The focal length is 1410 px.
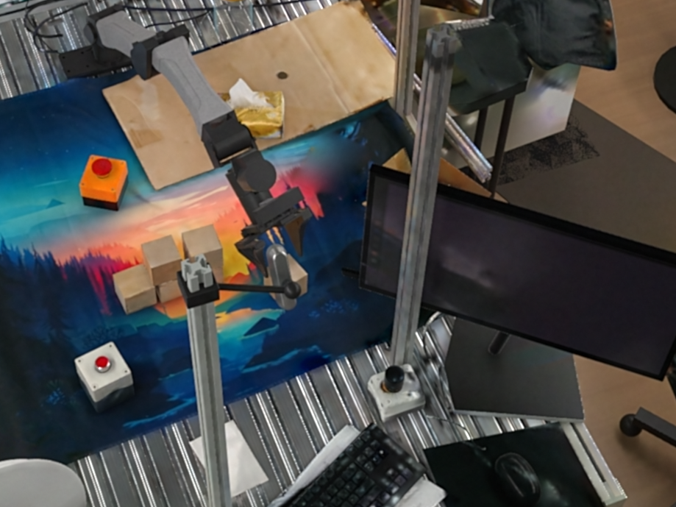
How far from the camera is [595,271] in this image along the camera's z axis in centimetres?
218.7

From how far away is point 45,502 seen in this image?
2.074 m

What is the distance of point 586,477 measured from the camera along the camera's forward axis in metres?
2.437

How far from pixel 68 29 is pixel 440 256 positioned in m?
1.129

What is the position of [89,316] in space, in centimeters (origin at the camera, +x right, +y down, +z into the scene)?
(-45.7, 11.6, 259.0)

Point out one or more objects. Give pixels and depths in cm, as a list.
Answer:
- orange button box (109, 173): 269.8 cm
- clear jar (237, 24): 293.9 cm
- white button box (112, 390): 244.0 cm
- black monitor (486, 255): 225.1 cm
- control box (397, 400): 245.4 cm
- wooden block (141, 288): 256.0 cm

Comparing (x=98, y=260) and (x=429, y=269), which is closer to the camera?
(x=429, y=269)

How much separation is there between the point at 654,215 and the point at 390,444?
59.32 inches

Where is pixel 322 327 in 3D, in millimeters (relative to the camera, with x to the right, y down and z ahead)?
(-28, 137, 2593)

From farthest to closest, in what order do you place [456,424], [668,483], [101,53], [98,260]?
1. [668,483]
2. [101,53]
3. [98,260]
4. [456,424]

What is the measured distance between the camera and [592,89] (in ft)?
12.902

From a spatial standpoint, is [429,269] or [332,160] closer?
[429,269]

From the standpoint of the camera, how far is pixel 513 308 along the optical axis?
2.341m

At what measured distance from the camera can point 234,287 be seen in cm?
180.0

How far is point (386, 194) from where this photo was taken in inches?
87.17

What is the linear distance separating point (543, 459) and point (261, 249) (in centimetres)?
61.4

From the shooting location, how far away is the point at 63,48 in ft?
9.763

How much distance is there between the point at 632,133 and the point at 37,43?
1.686 metres
